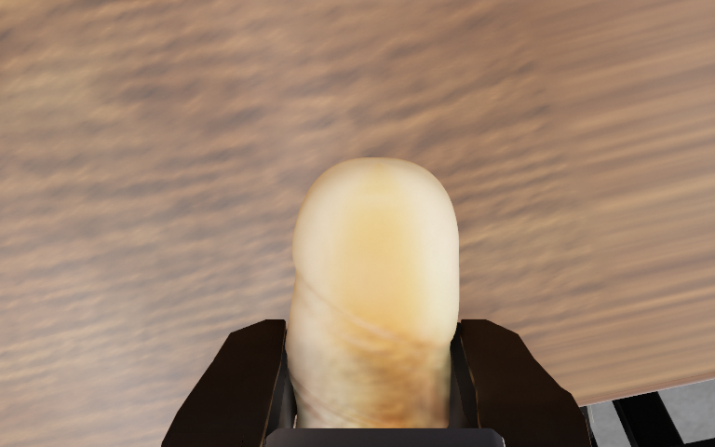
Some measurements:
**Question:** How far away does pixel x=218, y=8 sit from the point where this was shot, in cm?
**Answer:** 18.5

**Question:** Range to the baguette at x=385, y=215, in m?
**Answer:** 0.139

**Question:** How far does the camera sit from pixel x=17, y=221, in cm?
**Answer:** 21.0

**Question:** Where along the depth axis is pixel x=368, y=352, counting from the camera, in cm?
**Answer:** 14.3

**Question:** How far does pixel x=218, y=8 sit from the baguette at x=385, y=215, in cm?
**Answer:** 7.6

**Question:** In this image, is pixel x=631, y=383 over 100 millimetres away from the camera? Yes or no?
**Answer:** Yes

